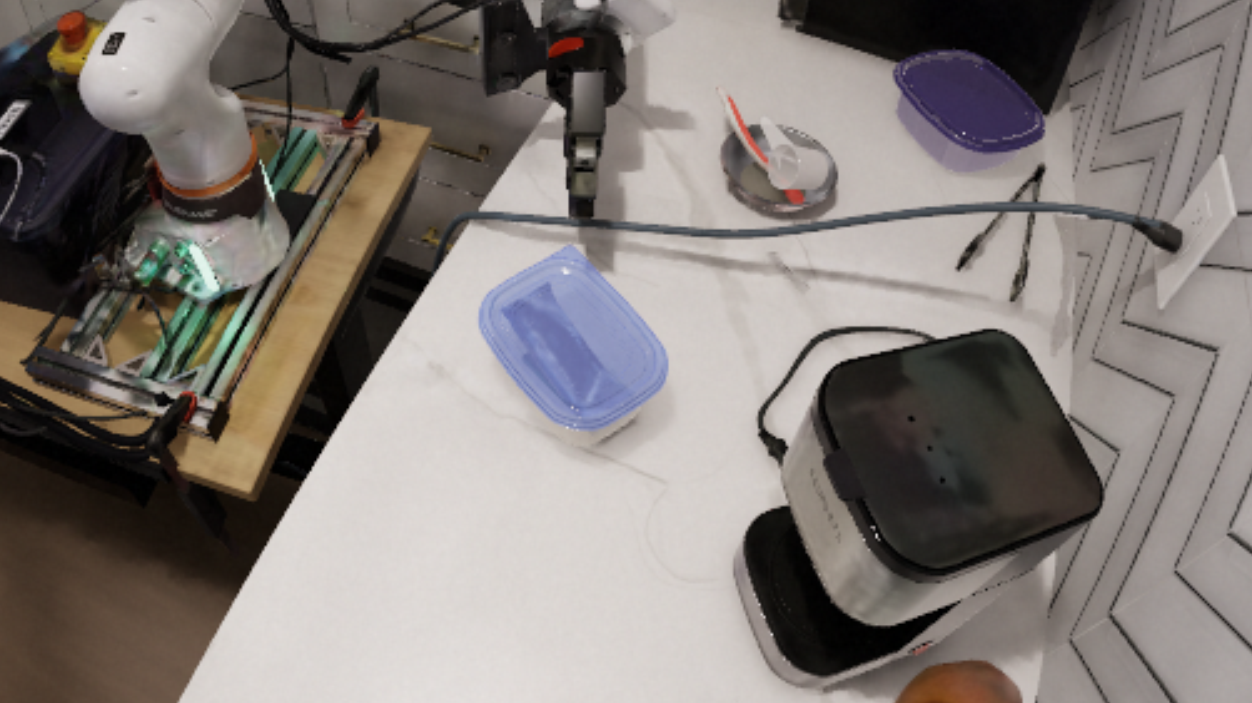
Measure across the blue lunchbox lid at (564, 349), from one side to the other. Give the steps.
Physical size ≈ 11.6 cm
Opposite edges: (519, 386), (625, 300)
Apparent size = √((625 − 519)² + (386 − 300)²) = 136 px
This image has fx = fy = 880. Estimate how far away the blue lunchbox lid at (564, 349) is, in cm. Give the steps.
Distance = focal length × physical size / apparent size = 880 × 11.6 / 136 = 75.1 cm
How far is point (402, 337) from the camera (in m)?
0.79
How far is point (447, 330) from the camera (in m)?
0.80
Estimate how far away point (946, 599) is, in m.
0.48
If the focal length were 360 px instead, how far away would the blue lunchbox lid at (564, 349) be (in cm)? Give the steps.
Distance = focal length × physical size / apparent size = 360 × 11.6 / 136 = 30.7 cm
